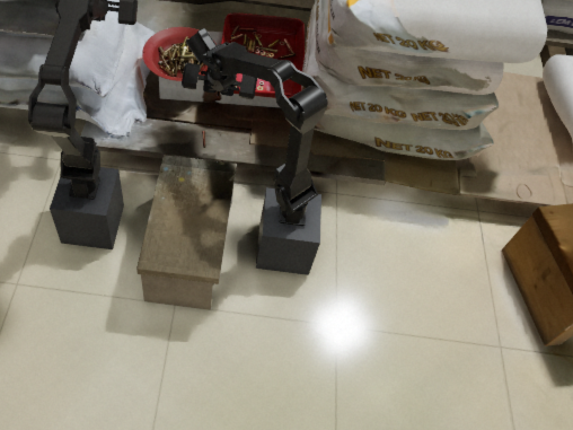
- In terms of distance from the camera, by what margin does the red tray at pixel x=263, y=24 exceed the small bench at pixel x=192, y=218 in m?
= 0.37
- how far apart the red plate at pixel x=152, y=50 and the red tray at pixel x=263, y=24
Give it in m.
= 0.35
- Would you say point x=391, y=181 is behind point x=59, y=358, depth-wise, from the camera's view? (Y/N)
= Y
- Find out if the red plate at pixel x=152, y=50 is farther than 1 m from the camera
(Y/N)
= Y
- what's the real distance point x=59, y=358 to the small bench at pixel x=192, y=218
Give it in m.
= 0.45
- Point x=21, y=354 is how far from point x=337, y=101 in m?
= 1.00
